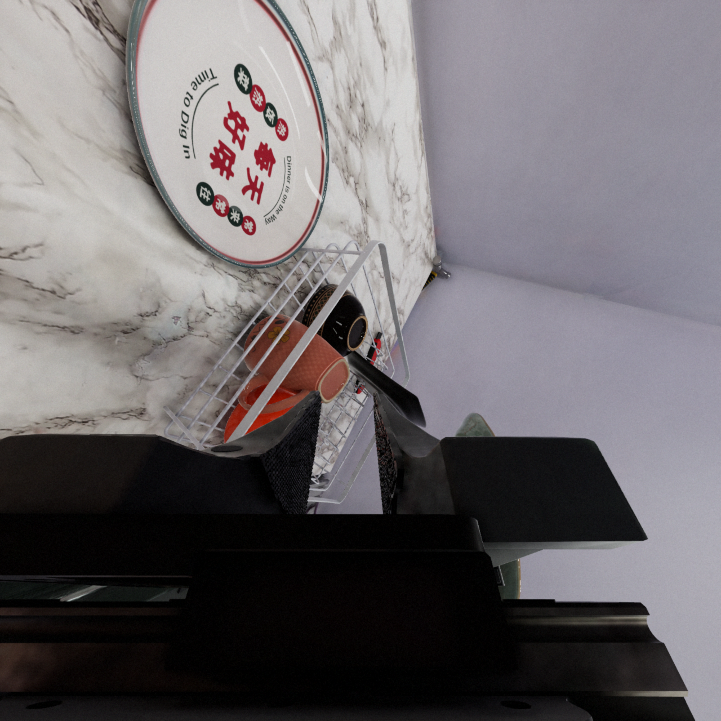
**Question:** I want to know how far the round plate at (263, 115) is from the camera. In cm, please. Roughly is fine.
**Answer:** 25 cm

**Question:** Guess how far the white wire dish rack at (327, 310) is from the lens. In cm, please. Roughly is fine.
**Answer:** 26 cm

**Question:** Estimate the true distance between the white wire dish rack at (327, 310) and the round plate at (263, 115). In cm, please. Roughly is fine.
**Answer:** 19 cm

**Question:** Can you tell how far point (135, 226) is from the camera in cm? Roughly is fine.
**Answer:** 21 cm

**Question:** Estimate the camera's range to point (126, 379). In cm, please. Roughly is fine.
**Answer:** 24 cm

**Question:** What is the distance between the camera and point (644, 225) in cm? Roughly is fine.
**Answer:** 50 cm

